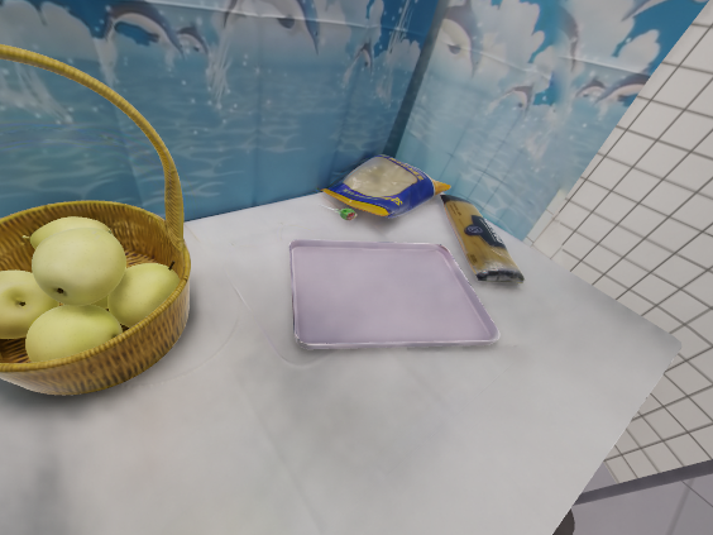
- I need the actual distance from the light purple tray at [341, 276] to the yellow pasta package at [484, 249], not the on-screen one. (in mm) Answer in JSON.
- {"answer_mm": 274}
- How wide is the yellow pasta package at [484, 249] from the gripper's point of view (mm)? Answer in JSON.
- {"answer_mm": 74}
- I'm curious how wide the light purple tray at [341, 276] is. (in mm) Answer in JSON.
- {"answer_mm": 300}
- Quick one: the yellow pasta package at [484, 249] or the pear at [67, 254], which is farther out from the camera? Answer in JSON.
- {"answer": "yellow pasta package"}
